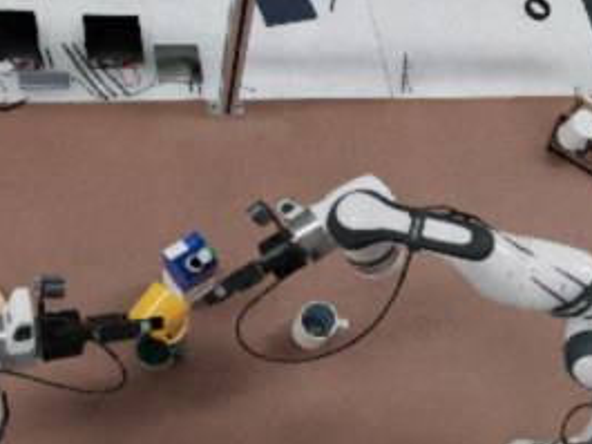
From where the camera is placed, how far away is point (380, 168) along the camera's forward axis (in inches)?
65.65

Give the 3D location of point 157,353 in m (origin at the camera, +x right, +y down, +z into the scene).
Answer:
(-0.265, 0.271, 1.396)

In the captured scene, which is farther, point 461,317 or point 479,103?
point 479,103

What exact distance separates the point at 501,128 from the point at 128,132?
0.987m

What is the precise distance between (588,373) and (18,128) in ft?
4.208

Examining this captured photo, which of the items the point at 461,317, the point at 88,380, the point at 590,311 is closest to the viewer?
the point at 590,311

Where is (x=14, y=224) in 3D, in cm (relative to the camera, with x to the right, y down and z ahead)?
(-55.6, 0.6, 146.3)

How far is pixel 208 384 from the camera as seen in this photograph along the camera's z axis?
1.390m

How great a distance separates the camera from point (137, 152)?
1.572 metres

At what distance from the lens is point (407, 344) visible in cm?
149.0

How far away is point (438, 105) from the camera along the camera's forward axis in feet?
5.842

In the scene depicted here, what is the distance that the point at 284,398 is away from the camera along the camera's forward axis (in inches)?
55.18

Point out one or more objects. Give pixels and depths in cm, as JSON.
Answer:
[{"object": "yellow mug", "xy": [146, 306], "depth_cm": 112.2}]

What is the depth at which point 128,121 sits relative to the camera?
1600 millimetres

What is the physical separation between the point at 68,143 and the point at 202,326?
1.674ft

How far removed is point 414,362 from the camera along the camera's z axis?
4.841ft

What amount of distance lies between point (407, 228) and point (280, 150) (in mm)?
737

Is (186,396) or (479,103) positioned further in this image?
(479,103)
